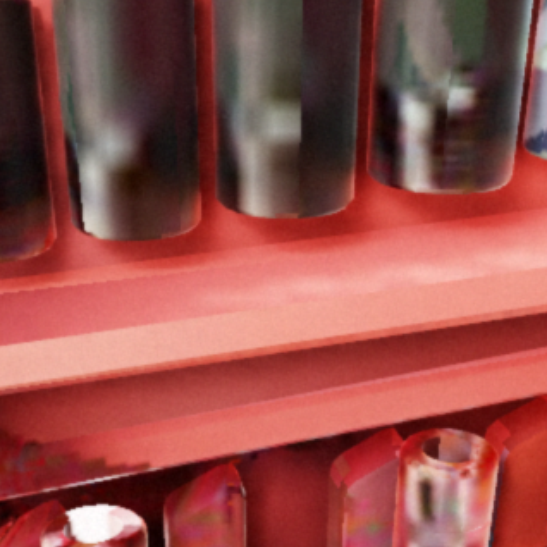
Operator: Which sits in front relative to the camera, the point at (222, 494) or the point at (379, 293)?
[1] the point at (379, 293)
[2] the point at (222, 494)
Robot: [1]
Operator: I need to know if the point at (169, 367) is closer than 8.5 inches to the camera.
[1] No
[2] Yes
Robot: [2]
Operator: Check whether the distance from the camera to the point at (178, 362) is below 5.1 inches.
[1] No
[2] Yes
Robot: [2]
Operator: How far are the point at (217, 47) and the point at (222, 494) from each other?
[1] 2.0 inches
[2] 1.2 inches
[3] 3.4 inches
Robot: [1]
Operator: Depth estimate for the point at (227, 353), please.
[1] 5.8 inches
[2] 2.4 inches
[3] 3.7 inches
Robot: [3]
